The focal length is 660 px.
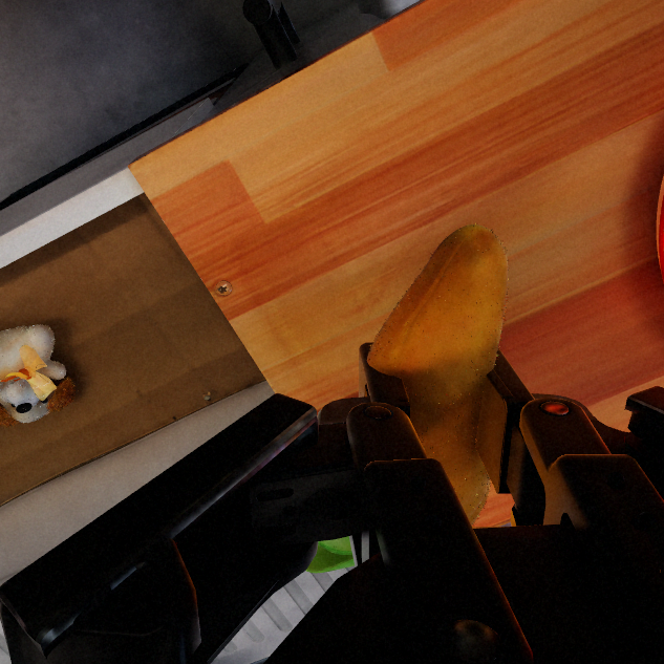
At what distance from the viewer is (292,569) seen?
0.118 metres

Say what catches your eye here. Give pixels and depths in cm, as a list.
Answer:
- small plush dog [34, 371]: 36.2 cm

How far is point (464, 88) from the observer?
0.809 feet

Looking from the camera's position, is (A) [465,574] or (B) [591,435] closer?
(A) [465,574]

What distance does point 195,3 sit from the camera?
2.408 feet

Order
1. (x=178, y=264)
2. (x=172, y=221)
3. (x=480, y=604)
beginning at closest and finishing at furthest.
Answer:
(x=480, y=604) → (x=172, y=221) → (x=178, y=264)

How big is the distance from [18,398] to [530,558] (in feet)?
1.126

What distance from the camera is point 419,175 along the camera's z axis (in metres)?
0.261

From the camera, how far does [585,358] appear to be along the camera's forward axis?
0.303m

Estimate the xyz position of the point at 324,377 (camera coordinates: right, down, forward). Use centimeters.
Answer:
(-0.3, 2.1, 30.2)

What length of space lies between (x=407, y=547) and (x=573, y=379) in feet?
0.816

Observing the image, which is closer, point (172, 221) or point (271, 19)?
point (172, 221)

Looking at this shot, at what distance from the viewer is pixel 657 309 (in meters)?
0.292

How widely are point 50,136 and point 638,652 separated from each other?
0.852 metres

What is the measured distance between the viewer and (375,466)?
0.098 metres

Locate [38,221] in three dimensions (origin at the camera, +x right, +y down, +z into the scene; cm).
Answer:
(-12.3, -4.6, 27.7)

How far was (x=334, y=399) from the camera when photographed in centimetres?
30.8

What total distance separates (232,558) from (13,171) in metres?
0.828
